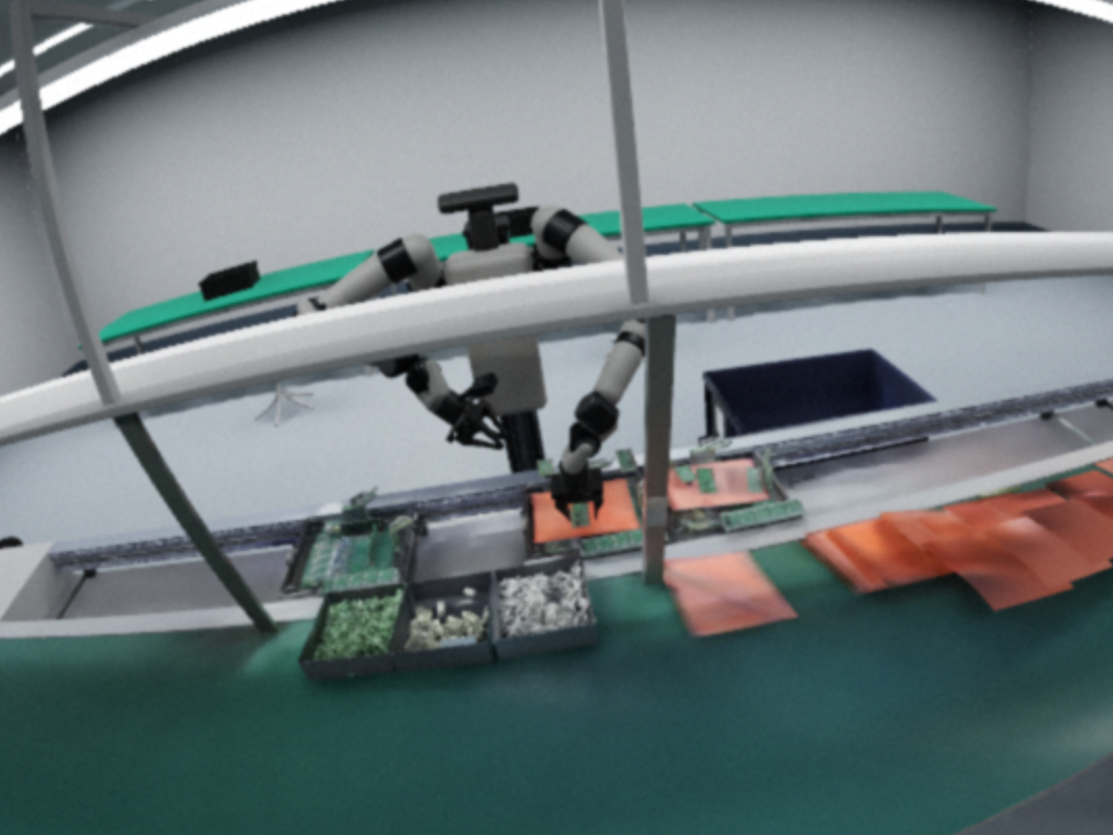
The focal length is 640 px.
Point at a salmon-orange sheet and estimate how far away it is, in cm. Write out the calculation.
Position in the image: (722, 585)
Edges: (671, 599), (772, 583)
Size in pixels = sqrt((772 - 671)^2 + (599 - 583)^2) = 102 px
Real size: about 17.6 cm
Depth = focal length * real size / size in pixels = 640 * 17.6 / 102 = 110.4 cm
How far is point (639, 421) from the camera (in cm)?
311.6
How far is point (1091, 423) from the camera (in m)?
1.632
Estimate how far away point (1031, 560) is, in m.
0.923
